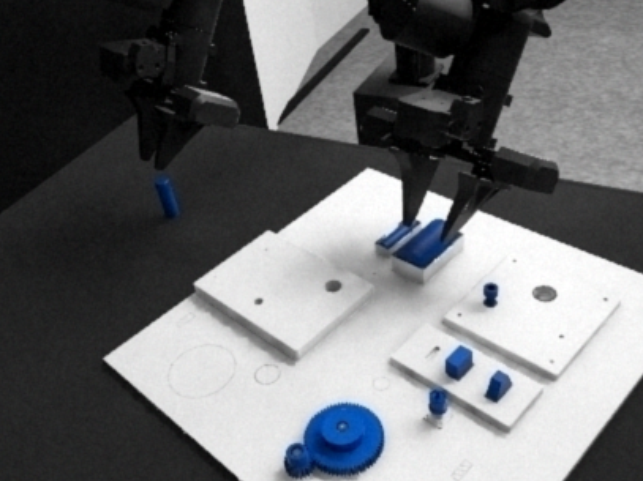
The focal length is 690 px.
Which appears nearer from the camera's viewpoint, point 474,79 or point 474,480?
point 474,480

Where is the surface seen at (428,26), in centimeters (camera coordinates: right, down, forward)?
(8.7, -17.5, 56.8)

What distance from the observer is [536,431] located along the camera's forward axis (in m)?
0.522

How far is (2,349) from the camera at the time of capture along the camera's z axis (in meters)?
0.677

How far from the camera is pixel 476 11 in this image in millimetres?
579

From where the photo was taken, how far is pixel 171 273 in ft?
2.416

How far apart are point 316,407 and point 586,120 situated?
202.5cm

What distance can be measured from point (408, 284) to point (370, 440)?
0.617 ft

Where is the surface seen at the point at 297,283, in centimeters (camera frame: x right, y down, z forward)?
(-2.3, 4.2, 66.8)

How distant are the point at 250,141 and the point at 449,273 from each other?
385 millimetres

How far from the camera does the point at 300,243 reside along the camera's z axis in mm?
738

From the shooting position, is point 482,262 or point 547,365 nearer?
point 547,365

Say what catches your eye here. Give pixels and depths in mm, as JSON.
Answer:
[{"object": "large blue gear", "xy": [326, 453], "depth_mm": 518}]

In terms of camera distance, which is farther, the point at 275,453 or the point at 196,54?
the point at 196,54

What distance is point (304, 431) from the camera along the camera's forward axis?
0.548 metres

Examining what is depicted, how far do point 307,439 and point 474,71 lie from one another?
0.343 m

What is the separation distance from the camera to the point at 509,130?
7.629 feet

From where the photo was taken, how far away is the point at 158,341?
649 millimetres
